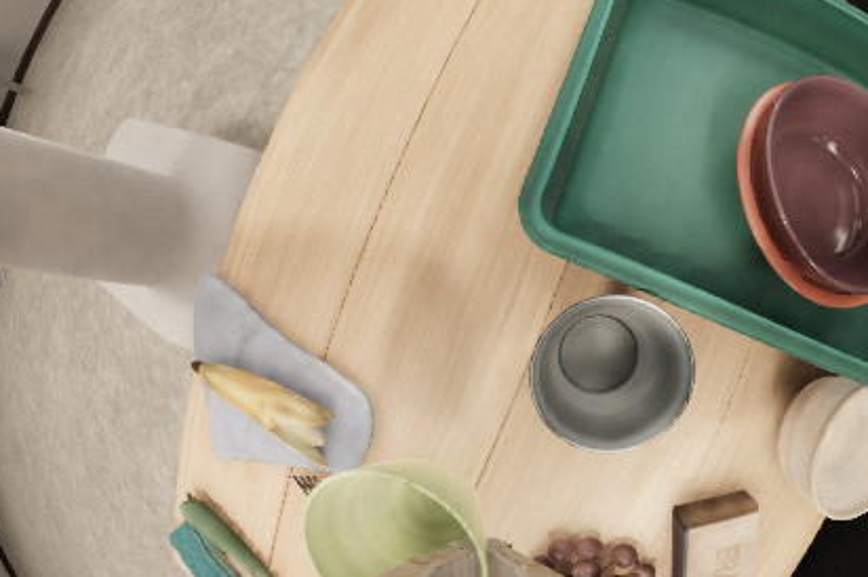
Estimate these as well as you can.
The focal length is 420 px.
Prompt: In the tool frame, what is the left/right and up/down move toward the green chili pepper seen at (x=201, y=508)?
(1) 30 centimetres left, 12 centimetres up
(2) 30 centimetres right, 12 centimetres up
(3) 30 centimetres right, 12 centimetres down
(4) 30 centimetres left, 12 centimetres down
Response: 4

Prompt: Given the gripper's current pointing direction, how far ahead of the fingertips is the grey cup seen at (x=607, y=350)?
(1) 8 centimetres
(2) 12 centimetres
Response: 2

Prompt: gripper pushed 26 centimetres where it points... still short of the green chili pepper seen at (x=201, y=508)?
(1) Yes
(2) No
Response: 2

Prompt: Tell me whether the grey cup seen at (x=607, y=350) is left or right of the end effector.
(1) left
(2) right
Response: 2

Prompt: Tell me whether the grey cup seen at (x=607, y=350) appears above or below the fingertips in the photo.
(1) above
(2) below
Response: 1

